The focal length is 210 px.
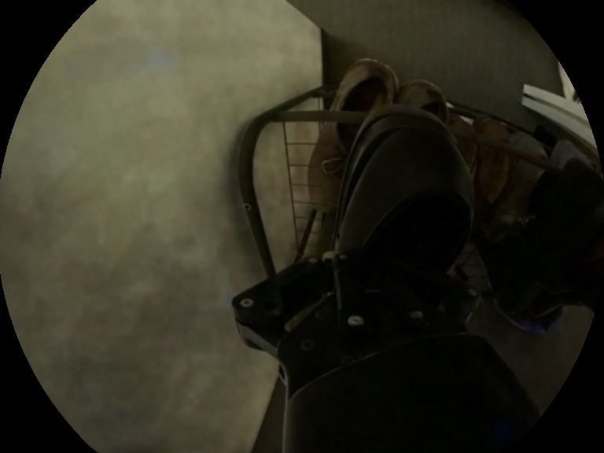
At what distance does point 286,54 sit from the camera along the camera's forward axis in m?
0.238

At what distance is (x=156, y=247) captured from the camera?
0.107m

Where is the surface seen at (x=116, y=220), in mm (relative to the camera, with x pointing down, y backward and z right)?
(-3, -77, -94)

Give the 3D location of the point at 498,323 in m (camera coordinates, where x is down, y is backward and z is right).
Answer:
(0.321, -0.425, 0.648)

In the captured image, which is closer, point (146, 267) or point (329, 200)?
point (146, 267)

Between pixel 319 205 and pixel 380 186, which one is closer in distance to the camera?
pixel 380 186

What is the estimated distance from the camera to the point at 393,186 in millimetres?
75

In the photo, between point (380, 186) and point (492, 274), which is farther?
point (492, 274)

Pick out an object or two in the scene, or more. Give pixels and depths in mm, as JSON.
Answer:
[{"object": "dark loafer", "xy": [402, 149], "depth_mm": 74}, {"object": "shoe rack", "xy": [269, 117], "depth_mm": 188}]

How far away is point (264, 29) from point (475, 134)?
0.851 feet

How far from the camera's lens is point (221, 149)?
0.158 m

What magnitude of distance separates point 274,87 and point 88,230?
0.825 feet

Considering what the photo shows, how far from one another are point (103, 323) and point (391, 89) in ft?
1.219

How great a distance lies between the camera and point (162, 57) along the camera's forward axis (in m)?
0.075

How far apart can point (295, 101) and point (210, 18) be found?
0.563ft

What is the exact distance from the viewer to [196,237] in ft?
0.475

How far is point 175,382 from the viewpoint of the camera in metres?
0.116

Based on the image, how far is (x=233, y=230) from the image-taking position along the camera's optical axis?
0.197m
